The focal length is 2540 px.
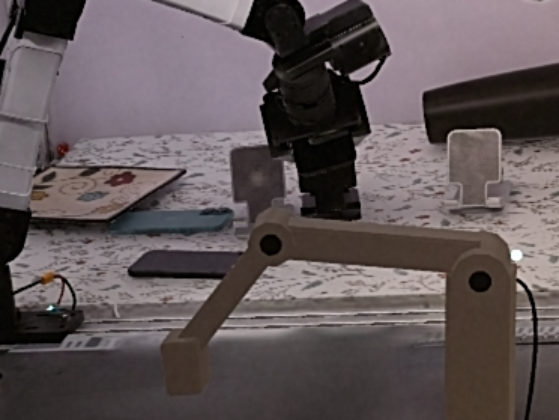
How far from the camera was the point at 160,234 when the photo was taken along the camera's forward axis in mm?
3106

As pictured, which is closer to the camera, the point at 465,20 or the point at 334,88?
the point at 334,88

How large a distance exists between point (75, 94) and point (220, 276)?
73.8cm

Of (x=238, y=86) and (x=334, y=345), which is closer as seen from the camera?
(x=334, y=345)

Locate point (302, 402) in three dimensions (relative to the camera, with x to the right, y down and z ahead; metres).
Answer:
(0.023, 0.188, 2.494)

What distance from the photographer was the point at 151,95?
3.544 metres

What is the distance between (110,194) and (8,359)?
58.6 centimetres

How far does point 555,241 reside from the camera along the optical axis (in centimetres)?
290.2

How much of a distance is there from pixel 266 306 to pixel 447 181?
331mm

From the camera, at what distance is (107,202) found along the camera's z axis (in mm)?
3228

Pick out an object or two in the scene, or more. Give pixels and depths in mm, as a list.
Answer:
- black phone [151, 261]: 2966 mm
- teal phone [149, 222]: 3130 mm
- patterned square board [63, 200]: 3266 mm

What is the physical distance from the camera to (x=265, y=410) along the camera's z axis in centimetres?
248.6

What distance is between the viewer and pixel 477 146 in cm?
304.1

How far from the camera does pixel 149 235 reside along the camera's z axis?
3105 millimetres

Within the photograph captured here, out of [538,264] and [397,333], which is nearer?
[397,333]

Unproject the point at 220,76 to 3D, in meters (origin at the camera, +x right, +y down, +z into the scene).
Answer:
(-0.082, -0.185, 3.513)

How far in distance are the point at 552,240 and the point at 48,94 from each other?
607 mm

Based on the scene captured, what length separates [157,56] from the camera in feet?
11.561
